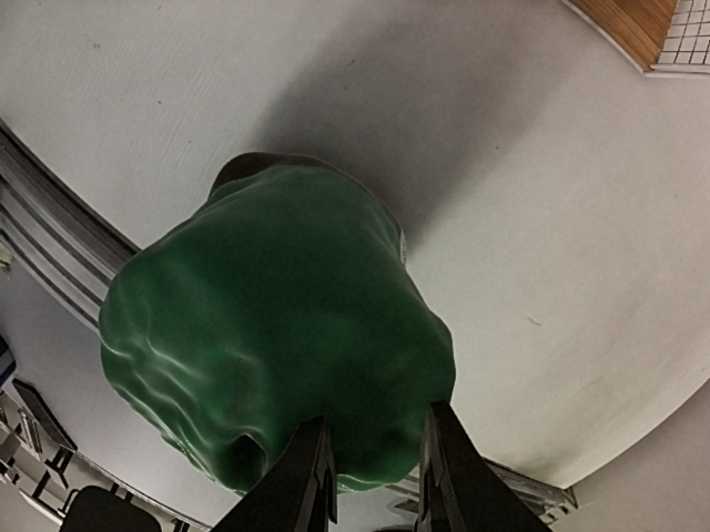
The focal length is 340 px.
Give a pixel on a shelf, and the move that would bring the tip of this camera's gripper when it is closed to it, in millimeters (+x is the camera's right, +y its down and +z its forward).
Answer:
(649, 30), offset (185, -195, 23)

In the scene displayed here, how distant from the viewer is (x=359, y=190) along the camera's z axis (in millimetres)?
141

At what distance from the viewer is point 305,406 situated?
0.078 metres

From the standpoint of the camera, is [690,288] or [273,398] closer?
[273,398]

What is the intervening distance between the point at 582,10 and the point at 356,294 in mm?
219

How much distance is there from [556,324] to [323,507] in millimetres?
238

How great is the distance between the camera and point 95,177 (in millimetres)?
197

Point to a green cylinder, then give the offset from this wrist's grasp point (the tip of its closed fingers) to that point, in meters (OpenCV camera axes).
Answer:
(267, 346), offset (-0.025, -0.025, -0.029)

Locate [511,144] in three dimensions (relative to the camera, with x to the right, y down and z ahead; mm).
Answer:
(95, -73, 181)

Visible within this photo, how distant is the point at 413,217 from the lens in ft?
0.674

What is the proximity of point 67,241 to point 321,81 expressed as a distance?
234 millimetres

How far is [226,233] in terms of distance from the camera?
71mm

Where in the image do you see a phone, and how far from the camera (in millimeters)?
(57, 433), 390 millimeters

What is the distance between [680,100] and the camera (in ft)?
0.484

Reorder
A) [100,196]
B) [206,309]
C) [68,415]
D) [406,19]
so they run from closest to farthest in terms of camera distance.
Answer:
[206,309] < [406,19] < [100,196] < [68,415]

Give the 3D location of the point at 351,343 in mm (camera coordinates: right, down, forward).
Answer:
(-1, 17, 74)

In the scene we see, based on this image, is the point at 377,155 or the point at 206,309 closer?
the point at 206,309

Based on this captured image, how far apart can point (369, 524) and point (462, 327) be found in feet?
1.392

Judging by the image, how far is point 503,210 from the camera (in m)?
0.200

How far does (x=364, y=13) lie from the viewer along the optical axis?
0.495ft
